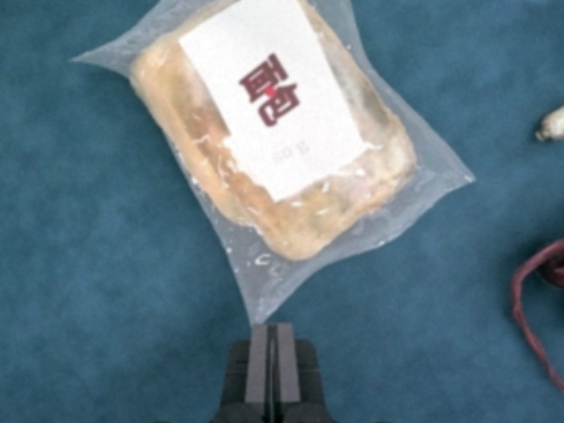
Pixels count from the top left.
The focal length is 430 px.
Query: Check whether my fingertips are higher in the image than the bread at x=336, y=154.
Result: no
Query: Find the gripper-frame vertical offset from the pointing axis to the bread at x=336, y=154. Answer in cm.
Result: up: 6.4
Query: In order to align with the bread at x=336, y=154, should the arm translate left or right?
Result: right
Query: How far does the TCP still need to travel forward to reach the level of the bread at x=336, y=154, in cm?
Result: 2.6
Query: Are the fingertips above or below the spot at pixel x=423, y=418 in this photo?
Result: above
